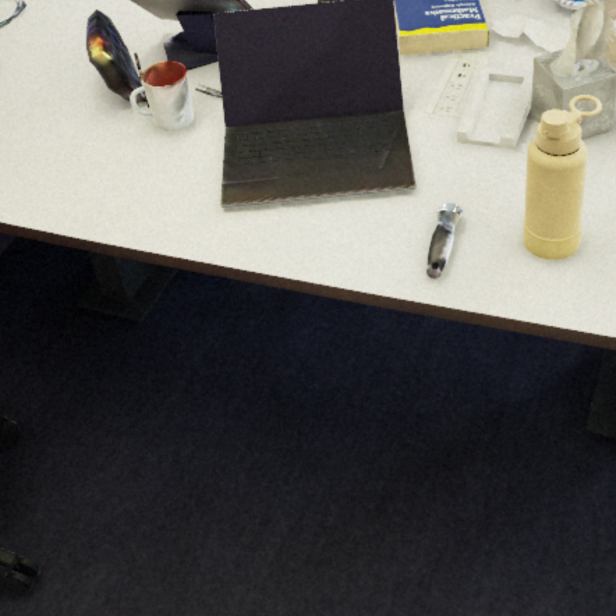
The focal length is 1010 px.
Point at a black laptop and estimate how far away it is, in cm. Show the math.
Location: (298, 88)
Edges: (223, 110), (402, 92)
Span in the image = sqrt((402 - 223)^2 + (110 - 92)^2) = 180 px
Real span ≈ 34.5 cm
Distance = focal length * real span / span in the image = 1010 * 34.5 / 180 = 193.6 cm
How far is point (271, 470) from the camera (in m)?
2.26
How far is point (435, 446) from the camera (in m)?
2.27
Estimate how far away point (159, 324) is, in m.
2.62
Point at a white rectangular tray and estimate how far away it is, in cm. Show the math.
Location: (496, 116)
Edges: (468, 98), (526, 117)
Span in the image = sqrt((526 - 468)^2 + (117 - 98)^2) = 61 px
Real span ≈ 12.1 cm
Distance = focal length * real span / span in the image = 1010 * 12.1 / 61 = 200.3 cm
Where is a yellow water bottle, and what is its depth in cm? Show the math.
Location: (556, 155)
Edges: (527, 170), (585, 180)
Span in the image = sqrt((585 - 527)^2 + (180 - 170)^2) = 59 px
Real span ≈ 8.8 cm
Distance = focal length * real span / span in the image = 1010 * 8.8 / 59 = 150.6 cm
